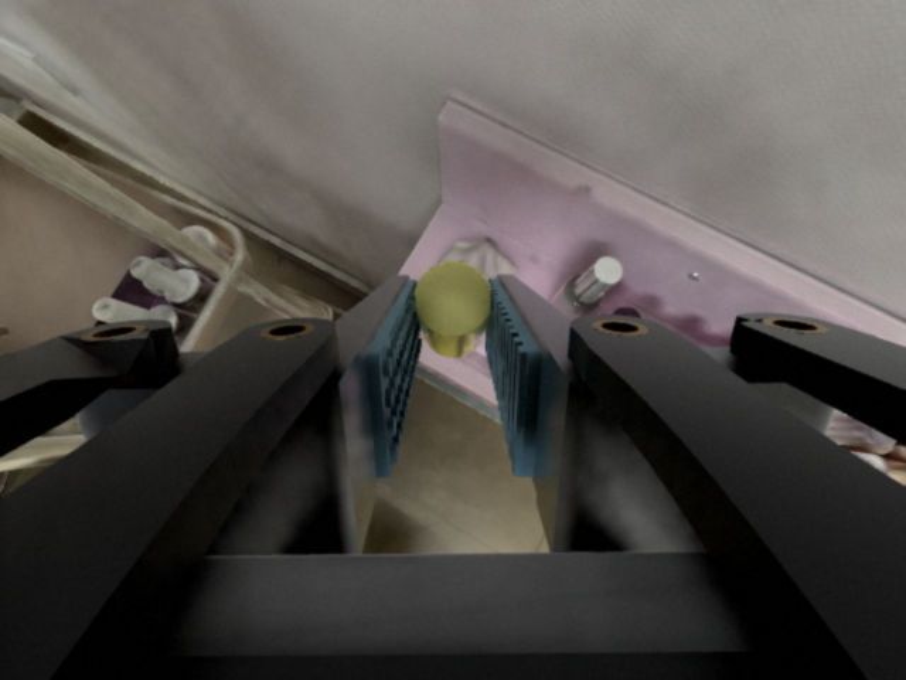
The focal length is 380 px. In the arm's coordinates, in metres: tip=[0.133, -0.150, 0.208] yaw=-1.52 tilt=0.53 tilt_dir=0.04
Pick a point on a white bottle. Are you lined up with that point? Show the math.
White bottle: pixel (176, 286)
Spot straight below the gripper: (453, 372)
Offset right in the image ≈ -0.234 m
Offset up in the image ≈ 0.082 m
Image right, in the arm's axes = (cos(yaw), sin(yaw)) = (cos(-1.52), sin(-1.52)) = (0.051, -0.999)
Image up, in the arm's axes = (-sin(yaw), cos(yaw)) = (0.999, 0.051)
Move = offset right · image right + offset up · image up = -0.234 · (0.051, -0.999) + 0.082 · (0.999, 0.051) = (0.070, 0.238) m
Goal = tip + move = (0.133, -0.150) + (0.070, 0.238) = (0.203, 0.088) m
Distance to move = √(0.070² + 0.238²) = 0.248 m
Lined up (within 0.02 m)? 0.248 ≥ 0.02, so no
